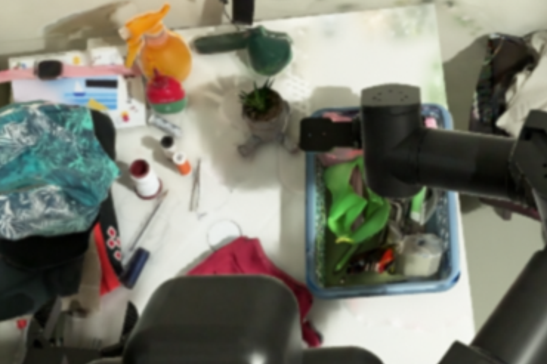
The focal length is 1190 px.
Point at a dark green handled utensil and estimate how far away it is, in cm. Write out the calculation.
Position in the image: (265, 52)
Endpoints: (209, 35), (292, 60)
Size in the image = sqrt((292 - 209)^2 + (60 - 35)^2) = 87 px
Physical size ≈ 14.2 cm
Distance = focal length * physical size / size in the image = 1190 * 14.2 / 87 = 194.2 cm
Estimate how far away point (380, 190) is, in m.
1.493
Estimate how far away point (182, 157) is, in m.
1.827
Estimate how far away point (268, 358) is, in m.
1.046
